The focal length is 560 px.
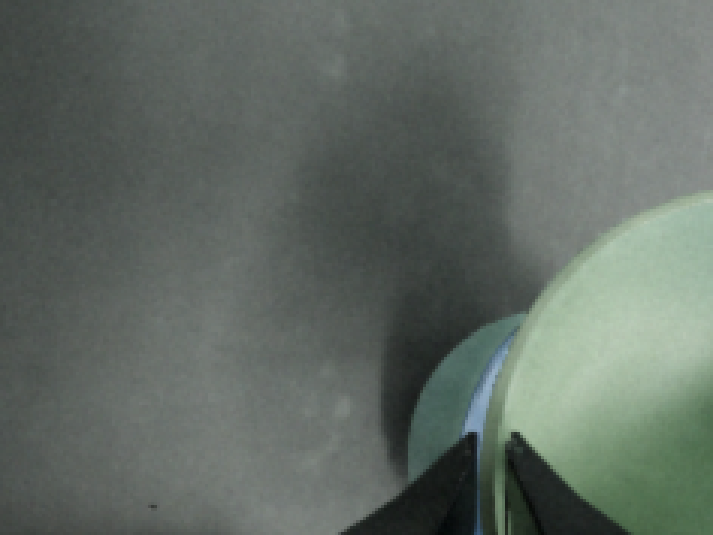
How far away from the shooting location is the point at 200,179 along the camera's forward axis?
9.67 inches

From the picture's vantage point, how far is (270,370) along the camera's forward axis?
25.2 centimetres

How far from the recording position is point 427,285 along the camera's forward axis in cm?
30.2

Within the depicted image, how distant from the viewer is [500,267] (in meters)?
0.334

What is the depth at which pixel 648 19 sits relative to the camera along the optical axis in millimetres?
447

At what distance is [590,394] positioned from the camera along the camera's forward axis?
0.539 ft

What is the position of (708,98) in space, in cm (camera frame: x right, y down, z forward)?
(34.5, -16.7, 51.4)

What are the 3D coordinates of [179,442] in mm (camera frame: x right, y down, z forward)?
(-62, 69, 231)

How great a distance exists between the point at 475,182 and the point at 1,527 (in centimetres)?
25.3

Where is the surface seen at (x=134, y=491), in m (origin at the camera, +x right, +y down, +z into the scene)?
(-0.075, 0.083, 0.221)

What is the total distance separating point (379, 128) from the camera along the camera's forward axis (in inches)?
11.52

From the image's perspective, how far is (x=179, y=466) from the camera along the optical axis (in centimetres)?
23.0

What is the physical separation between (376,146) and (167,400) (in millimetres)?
146

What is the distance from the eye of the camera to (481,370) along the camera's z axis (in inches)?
8.82
